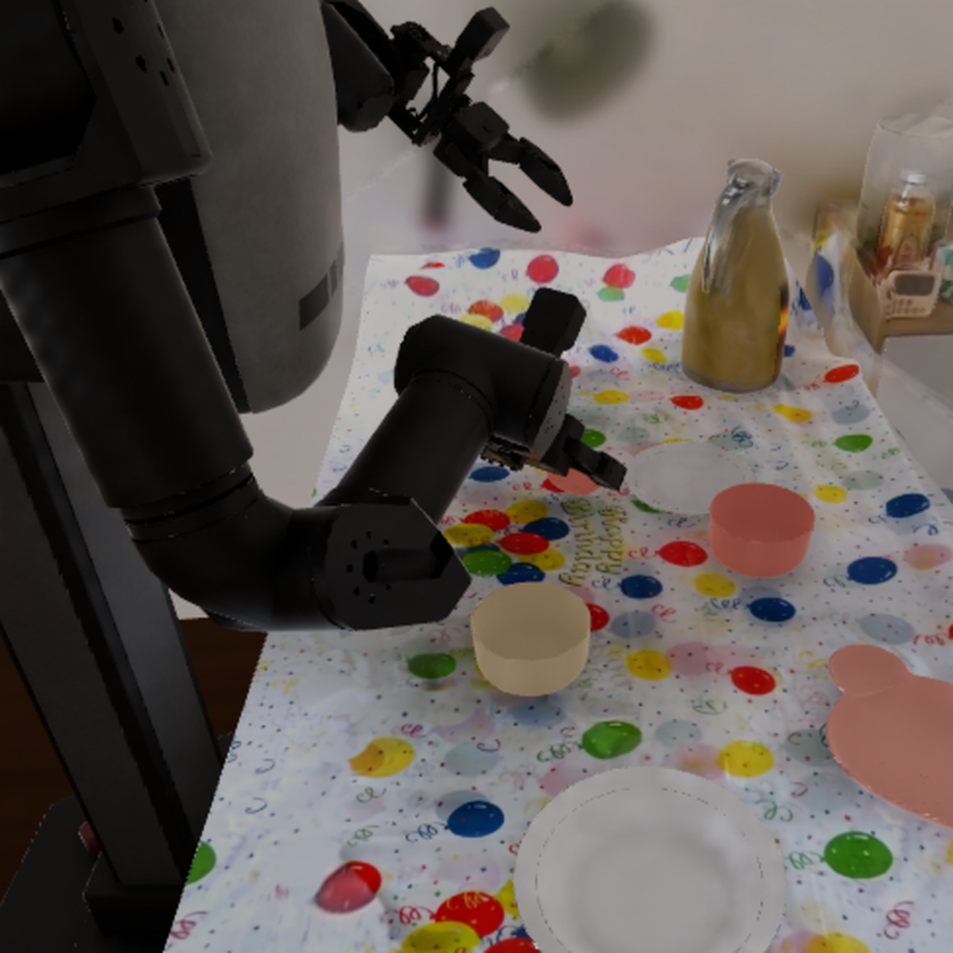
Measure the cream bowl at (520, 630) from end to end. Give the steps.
True size ~ 10.1 cm
Edge pixels: (472, 639), (588, 639)
Size in the image = 588 - 472 = 116 px
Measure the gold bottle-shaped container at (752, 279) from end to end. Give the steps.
True size ~ 28.5 cm
Edge pixels: (729, 391), (750, 159)
Size in the image = sqrt((750 - 729)**2 + (391 - 159)**2) = 233 px
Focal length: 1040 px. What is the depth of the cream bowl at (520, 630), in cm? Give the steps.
Distance from the camera = focal length * true size / size in the image = 1040 * 10.1 / 116 = 90.6 cm
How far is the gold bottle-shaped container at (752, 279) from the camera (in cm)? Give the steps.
Distance from the camera = focal length * true size / size in the image = 1040 * 28.5 / 233 = 127.2 cm
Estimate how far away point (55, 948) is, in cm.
122.9
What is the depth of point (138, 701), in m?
1.018
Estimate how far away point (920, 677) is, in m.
0.923
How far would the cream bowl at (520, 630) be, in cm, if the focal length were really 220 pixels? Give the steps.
Distance from the camera = focal length * true size / size in the image = 220 * 10.1 / 116 = 19.2 cm
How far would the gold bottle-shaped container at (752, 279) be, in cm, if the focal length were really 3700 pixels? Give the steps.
Distance from the camera = focal length * true size / size in the image = 3700 * 28.5 / 233 = 452.6 cm
